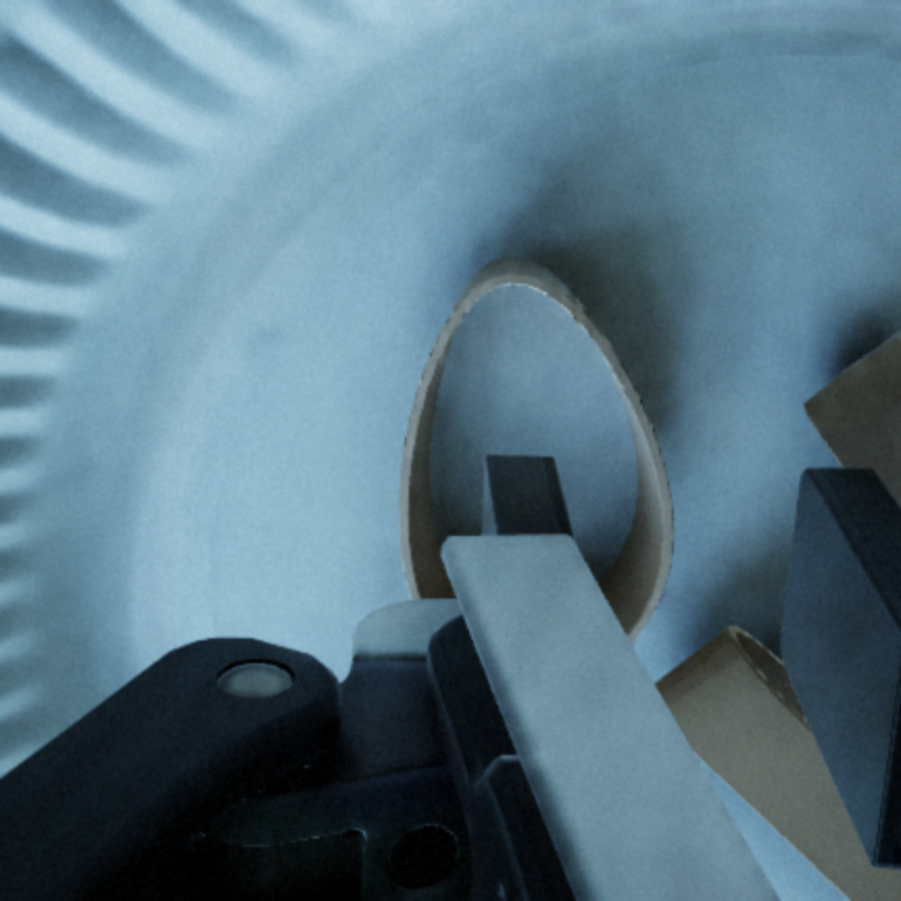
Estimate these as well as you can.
If I want the fingers aimed exactly at the rubber band located at (426, 572), how do I shift them without going forward?
Options: left 0.024 m / down 0.010 m | right 0.024 m / down 0.010 m
left 0.024 m / down 0.010 m
If I want the fingers aimed exactly at the point at (893, 163), how do I shift them without going forward?
Options: left 0.025 m / up 0.035 m | right 0.025 m / down 0.035 m | right 0.025 m / up 0.035 m | left 0.025 m / down 0.035 m
right 0.025 m / up 0.035 m
If I want the fingers aimed exactly at the point at (21, 188), how do I shift them without going forward?
Options: right 0.064 m / up 0.035 m | left 0.064 m / down 0.035 m | left 0.064 m / up 0.035 m | right 0.064 m / down 0.035 m
left 0.064 m / up 0.035 m
Along the line the hand is pointing, how far ahead of the fingertips does the rubber band located at (426, 572) lie?
Options: 0.033 m | 0.017 m
0.017 m
What distance along the pointing axis separates the jaws from the point at (893, 163)?
0.021 m.
how far ahead of the gripper tips is the point at (21, 188) along its axis
0.009 m.
